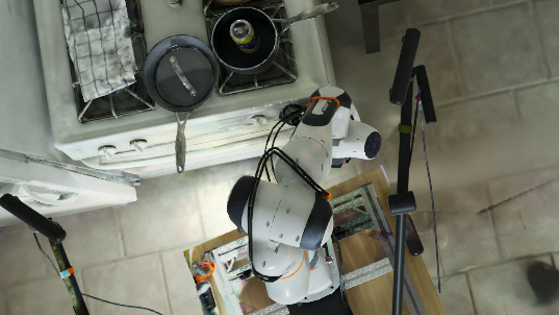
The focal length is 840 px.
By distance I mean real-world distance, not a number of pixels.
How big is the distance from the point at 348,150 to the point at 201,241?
4.182ft

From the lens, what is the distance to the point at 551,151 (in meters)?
3.03

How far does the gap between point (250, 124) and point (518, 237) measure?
1.21 m

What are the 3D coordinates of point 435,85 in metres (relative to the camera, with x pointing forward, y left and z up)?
(3.102, -0.577, 0.268)

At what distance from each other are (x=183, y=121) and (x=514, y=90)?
1.38 meters

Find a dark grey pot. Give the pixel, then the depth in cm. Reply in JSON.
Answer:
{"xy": [226, 48], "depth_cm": 223.5}

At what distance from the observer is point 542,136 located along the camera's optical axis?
3037 millimetres

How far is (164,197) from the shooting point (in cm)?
319.0

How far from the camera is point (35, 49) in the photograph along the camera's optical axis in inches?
93.74

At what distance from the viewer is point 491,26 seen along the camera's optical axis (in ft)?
10.15

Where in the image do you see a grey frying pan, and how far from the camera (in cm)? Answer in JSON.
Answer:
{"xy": [152, 59], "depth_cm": 227.2}

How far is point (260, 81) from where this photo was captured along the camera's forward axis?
2.27m

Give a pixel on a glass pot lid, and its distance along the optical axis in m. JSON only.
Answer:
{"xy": [178, 83], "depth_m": 2.256}

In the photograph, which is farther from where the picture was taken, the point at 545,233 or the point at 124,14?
the point at 545,233

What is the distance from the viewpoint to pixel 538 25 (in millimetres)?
3074

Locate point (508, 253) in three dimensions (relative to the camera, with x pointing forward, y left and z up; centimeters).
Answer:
(301.5, -82.3, -34.6)

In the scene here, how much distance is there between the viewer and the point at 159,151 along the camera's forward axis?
254.8 cm

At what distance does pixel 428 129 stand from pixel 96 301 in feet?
4.58

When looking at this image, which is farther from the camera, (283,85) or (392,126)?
(392,126)

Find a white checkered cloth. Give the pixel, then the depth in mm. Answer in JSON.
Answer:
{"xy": [111, 66], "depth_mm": 2265}

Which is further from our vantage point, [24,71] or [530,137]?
[530,137]
